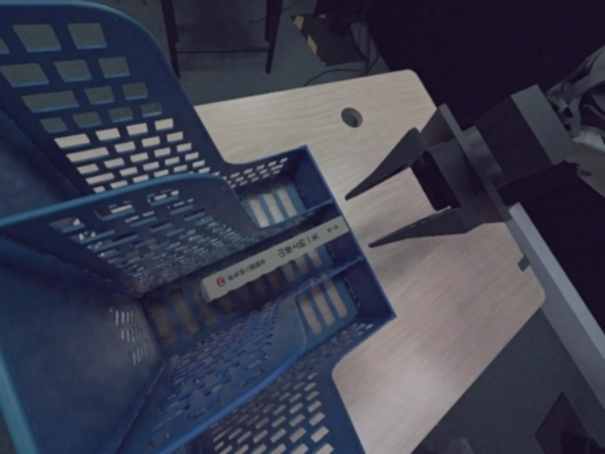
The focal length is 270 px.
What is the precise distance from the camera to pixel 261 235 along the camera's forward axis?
13.47 inches

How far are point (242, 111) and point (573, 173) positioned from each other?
1508 millimetres

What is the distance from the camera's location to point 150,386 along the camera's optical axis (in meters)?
0.175

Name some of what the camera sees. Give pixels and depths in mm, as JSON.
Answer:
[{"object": "white book", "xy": [330, 228], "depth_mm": 231}]

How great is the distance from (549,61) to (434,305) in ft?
4.359

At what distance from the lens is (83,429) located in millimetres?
98

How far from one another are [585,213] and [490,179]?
5.375 feet

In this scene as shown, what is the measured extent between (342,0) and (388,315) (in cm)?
171.6

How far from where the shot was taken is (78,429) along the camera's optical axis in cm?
9.5

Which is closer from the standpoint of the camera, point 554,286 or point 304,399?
point 304,399

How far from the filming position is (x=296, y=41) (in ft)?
4.737

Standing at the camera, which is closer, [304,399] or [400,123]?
[304,399]

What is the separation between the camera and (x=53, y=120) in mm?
925

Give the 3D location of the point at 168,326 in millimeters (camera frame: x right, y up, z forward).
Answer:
(-160, -120, 328)

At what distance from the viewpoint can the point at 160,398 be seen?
0.472 ft

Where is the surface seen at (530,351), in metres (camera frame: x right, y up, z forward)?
(1.183, -0.644, 1.417)

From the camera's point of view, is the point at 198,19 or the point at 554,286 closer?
the point at 198,19

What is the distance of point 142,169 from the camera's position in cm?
23.6
